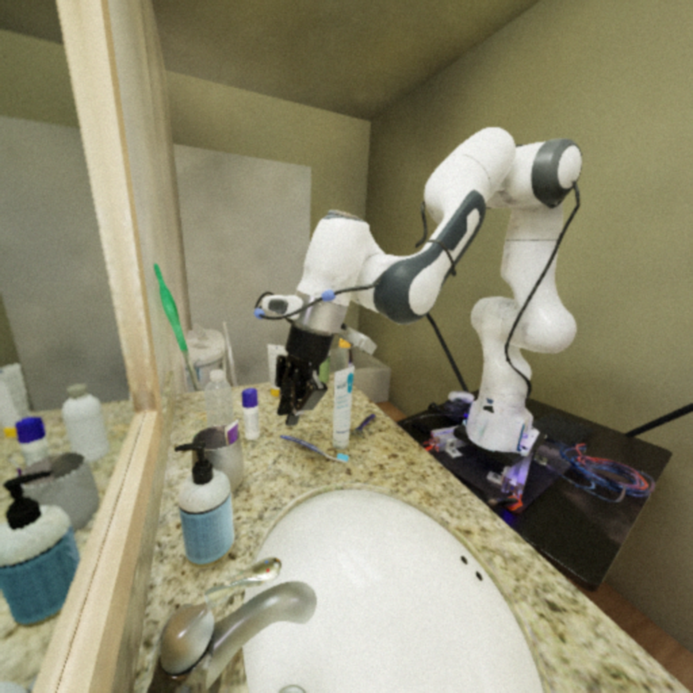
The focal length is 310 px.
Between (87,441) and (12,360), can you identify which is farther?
(87,441)

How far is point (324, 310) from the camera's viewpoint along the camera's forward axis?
46.6 centimetres

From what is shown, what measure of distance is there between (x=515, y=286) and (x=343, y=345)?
0.460m

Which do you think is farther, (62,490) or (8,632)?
(62,490)

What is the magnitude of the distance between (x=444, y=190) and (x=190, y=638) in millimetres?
656

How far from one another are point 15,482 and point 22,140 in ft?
0.796

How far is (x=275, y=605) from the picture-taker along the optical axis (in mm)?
323

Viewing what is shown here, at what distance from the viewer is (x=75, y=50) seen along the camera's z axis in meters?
0.359

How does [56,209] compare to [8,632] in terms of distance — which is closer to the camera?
[8,632]

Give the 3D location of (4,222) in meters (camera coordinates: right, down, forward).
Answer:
(-0.221, -0.080, 0.198)

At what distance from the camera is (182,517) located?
1.353 ft

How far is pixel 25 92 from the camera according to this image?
238 mm

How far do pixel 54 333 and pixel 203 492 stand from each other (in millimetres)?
260

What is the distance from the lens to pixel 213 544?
424 mm

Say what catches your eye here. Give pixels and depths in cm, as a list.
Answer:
- slender rod (172, 317): 86.1 cm
- soap pump bottle (213, 521): 41.5 cm
- tap handle (191, 627): 29.0 cm
- face wash tube (344, 387): 67.5 cm

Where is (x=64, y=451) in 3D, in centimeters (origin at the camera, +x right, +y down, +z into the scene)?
(-22.8, 8.5, 24.9)

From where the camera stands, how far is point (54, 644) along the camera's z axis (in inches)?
8.32

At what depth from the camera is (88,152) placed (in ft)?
1.228
